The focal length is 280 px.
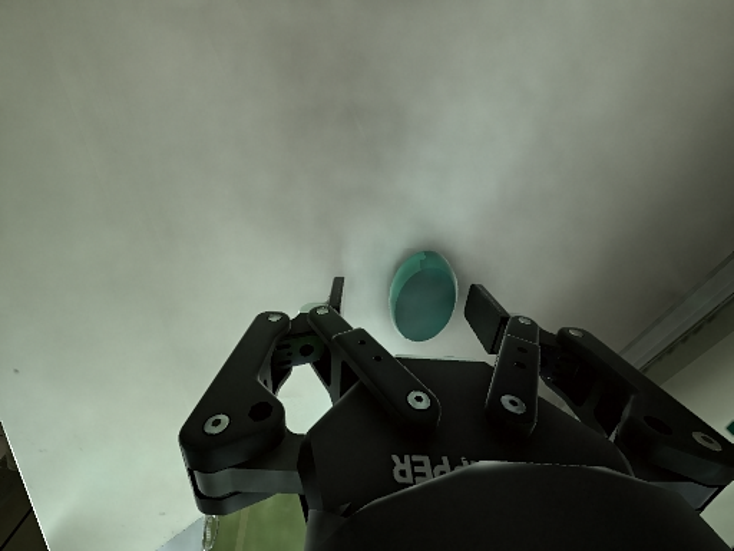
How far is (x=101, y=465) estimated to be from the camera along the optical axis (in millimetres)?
282

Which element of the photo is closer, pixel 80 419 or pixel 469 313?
pixel 469 313

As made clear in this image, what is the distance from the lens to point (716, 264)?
172 millimetres

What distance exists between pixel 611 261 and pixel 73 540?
672mm

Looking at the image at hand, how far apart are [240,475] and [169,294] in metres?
0.155

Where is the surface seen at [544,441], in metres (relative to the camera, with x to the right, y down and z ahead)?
(0.045, 0.042, 0.072)

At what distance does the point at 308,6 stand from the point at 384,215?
94 mm

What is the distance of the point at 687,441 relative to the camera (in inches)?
2.85

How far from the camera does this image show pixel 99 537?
0.366 m

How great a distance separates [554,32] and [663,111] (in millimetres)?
67

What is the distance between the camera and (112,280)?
17.8 cm

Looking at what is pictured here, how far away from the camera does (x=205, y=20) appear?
0.117 m

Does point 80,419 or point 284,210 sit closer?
point 284,210

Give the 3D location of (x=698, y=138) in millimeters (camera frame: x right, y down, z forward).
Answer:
(163, -67, 138)

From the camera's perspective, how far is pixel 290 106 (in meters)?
0.132

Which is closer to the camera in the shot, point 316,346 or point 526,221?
point 316,346

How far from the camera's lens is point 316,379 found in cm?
22.2

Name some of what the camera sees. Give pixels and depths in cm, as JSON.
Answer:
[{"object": "teal oval block", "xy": [430, 284], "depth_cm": 16.1}]
